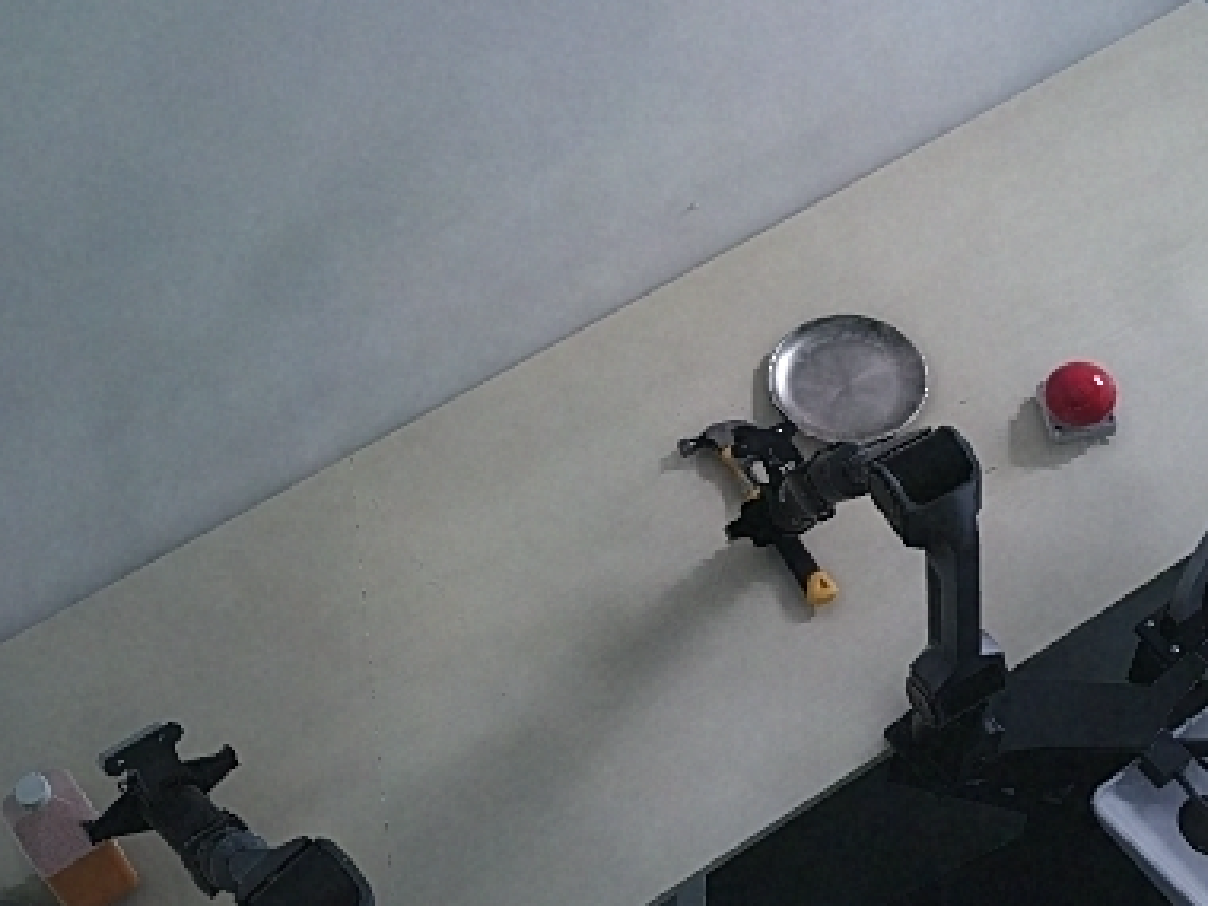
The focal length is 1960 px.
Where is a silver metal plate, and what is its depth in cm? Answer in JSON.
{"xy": [853, 386], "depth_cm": 248.0}
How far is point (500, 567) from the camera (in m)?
2.341
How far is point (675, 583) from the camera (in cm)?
232.3
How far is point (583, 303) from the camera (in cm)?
250.4
